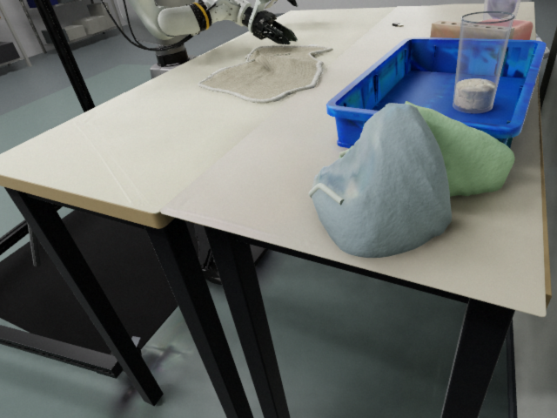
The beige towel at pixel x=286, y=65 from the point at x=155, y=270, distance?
101.7 cm
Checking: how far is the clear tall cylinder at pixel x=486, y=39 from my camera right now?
51.9 cm
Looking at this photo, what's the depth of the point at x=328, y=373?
110.6 cm
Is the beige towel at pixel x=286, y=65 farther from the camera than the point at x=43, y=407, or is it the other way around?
The point at x=43, y=407
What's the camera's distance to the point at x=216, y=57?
104.7 cm
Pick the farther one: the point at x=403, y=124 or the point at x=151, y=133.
The point at x=151, y=133
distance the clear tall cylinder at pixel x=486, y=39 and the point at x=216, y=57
71.2 cm
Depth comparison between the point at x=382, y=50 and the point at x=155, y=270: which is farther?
The point at x=155, y=270
